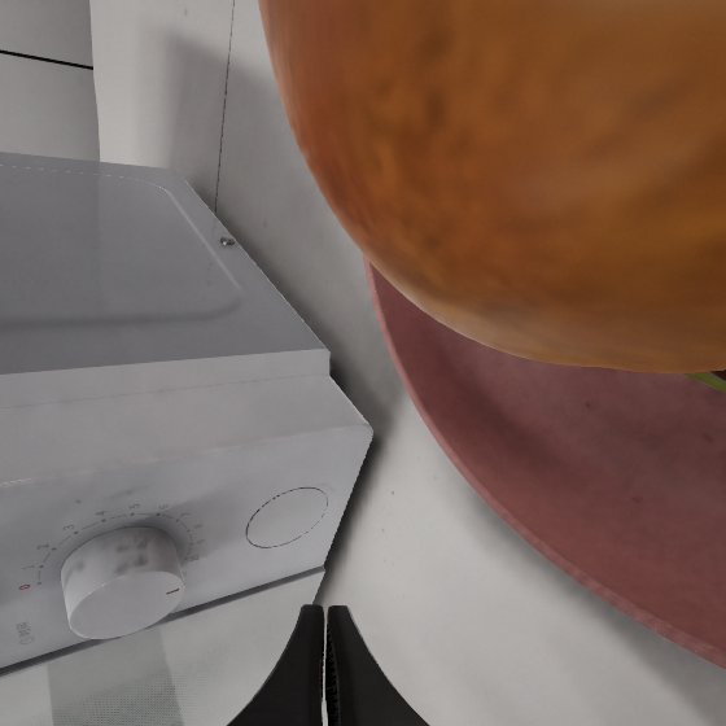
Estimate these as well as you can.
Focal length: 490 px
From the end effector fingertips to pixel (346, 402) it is 8.5 centimetres.
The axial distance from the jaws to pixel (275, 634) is 10.5 centimetres.
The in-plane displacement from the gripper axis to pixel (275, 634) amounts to 2.3 centimetres left and 8.1 centimetres down.
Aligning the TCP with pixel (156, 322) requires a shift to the left.
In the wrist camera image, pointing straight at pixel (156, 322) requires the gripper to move up.
